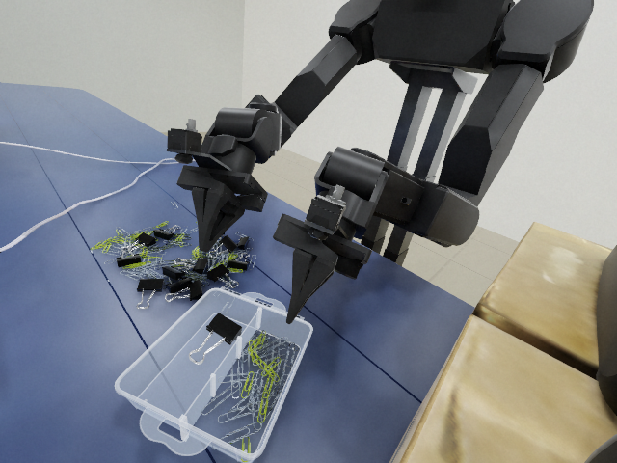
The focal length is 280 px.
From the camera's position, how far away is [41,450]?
0.233m

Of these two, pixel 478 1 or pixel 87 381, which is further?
pixel 478 1

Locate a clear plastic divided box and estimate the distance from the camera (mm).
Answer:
(161,397), 280 mm

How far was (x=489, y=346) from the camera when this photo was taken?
0.192 meters

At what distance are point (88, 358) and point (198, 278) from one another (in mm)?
166

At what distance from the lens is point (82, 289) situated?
0.390m

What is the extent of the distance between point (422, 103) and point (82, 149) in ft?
3.491

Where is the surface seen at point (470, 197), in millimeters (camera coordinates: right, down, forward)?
(302, -64, 513)

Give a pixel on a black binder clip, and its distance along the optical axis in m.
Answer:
(228, 331), 0.348 m

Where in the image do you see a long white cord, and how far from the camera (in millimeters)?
[13, 243], 397 millimeters

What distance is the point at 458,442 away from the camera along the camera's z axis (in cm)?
13.4

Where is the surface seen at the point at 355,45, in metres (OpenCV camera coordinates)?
(0.116, -0.461, 0.685)

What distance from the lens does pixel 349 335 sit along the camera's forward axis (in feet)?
1.285

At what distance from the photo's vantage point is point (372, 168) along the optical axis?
0.301m

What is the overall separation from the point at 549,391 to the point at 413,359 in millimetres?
218

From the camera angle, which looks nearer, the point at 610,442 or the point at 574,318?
the point at 610,442

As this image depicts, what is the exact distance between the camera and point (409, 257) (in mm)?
2084

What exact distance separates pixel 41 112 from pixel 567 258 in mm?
1830

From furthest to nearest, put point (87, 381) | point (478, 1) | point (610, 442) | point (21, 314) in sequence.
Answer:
point (478, 1), point (21, 314), point (87, 381), point (610, 442)

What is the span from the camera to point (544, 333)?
0.211m
